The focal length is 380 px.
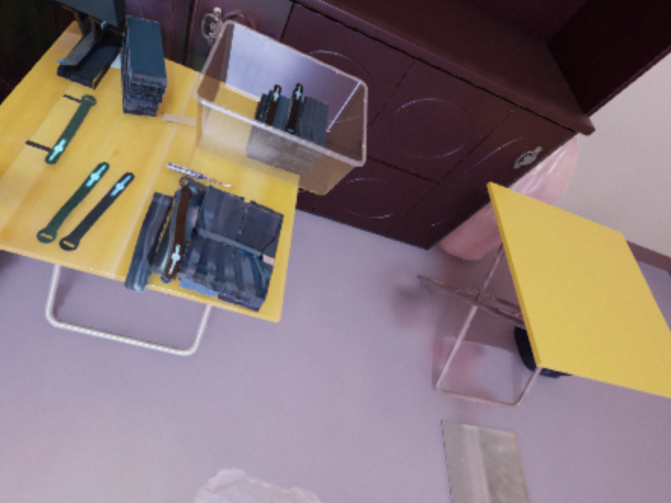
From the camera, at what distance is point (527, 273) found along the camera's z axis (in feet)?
3.655

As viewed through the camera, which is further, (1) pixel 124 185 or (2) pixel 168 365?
(2) pixel 168 365

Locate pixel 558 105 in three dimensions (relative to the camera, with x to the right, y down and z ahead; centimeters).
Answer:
(62.1, -41.4, 120.1)

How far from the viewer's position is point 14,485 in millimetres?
727

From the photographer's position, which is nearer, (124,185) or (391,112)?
(124,185)

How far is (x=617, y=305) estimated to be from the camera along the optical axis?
123.3 centimetres

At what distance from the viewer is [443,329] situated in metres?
1.571

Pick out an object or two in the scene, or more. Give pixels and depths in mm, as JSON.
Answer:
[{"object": "clear plastic box", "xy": [232, 132], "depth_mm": 739}, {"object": "black strap", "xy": [78, 232], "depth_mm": 581}]

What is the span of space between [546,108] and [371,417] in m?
1.041

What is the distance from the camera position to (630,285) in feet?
4.366

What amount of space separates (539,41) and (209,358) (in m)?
1.546

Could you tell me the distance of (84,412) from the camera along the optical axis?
2.805ft

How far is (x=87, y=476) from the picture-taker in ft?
2.615

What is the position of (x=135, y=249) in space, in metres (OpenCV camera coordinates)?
(-0.338, -0.004, 0.597)

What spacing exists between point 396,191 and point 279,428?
902 millimetres

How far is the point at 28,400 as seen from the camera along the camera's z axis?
2.662ft

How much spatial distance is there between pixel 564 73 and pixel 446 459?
1.311m

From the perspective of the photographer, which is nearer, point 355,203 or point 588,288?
point 588,288
